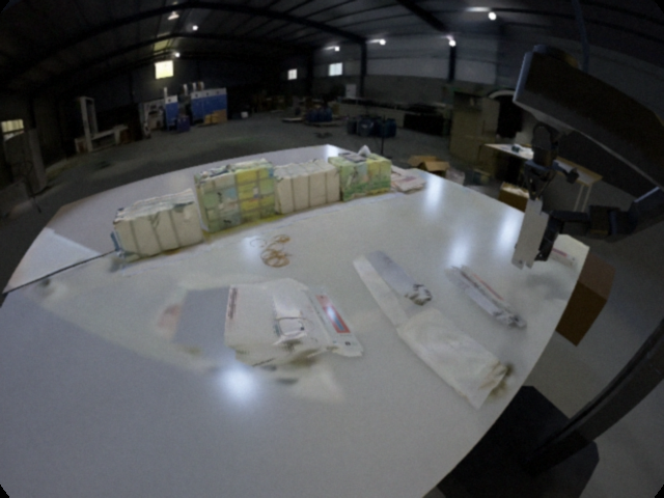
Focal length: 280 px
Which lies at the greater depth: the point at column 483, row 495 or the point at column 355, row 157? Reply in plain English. Probably the point at column 355, row 157.
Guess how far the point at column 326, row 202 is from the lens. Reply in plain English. The depth is 1.2m.
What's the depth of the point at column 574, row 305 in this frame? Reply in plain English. Roughly 1.4m.
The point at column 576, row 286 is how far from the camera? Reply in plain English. Its depth is about 1.3m.
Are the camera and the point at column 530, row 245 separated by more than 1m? No
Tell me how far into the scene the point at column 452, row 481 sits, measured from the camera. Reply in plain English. The camera is 0.7m from the point at column 452, row 481.
